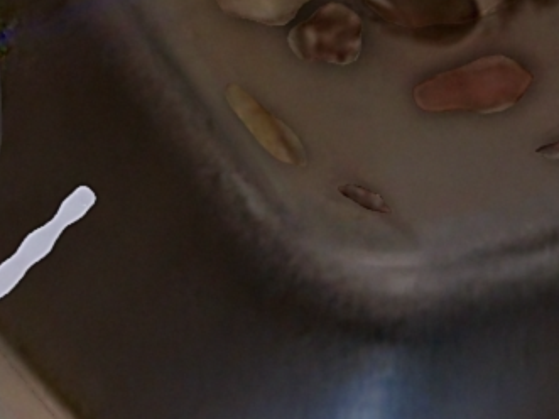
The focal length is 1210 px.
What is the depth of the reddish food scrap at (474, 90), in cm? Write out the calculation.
Real size ≈ 5.1 cm
Edge pixels: (424, 110), (526, 70)
Apparent size = √((526 - 424)² + (110 - 70)²) = 110 px
Distance from the camera = focal length × real size / apparent size = 1210 × 5.1 / 110 = 56.1 cm
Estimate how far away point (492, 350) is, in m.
0.522
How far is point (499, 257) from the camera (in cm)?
57.7
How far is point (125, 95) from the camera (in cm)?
55.4
